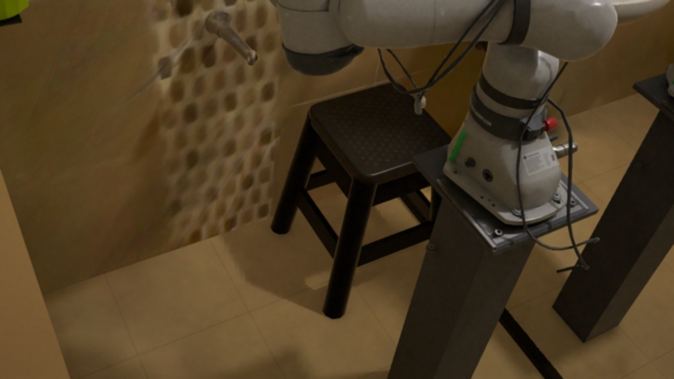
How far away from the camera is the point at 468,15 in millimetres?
942

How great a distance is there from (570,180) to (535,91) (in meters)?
0.172

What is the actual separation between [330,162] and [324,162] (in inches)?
1.32

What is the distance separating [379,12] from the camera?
3.007 ft

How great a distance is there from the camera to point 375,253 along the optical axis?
1895mm

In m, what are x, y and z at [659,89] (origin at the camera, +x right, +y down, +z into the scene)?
(0.670, -0.207, 1.493)

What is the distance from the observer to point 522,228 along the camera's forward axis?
3.852ft

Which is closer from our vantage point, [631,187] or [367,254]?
[631,187]

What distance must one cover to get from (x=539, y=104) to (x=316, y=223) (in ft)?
3.098

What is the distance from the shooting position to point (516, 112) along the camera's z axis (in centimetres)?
111.1

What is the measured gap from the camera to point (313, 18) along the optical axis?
0.976 m

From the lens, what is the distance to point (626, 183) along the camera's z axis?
1.667m

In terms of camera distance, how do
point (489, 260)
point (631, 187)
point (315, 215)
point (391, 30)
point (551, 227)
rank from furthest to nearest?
point (315, 215)
point (631, 187)
point (489, 260)
point (551, 227)
point (391, 30)

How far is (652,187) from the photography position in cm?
160.4

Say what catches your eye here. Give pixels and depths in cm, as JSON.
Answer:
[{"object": "metal bathroom fixture", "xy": [218, 24], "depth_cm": 156.0}, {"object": "dark stool", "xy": [380, 129], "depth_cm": 177.8}]

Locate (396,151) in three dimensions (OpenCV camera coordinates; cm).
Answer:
(14.3, -9.3, 172.8)

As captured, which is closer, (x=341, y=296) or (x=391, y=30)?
(x=391, y=30)

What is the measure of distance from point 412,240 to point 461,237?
64.2 cm
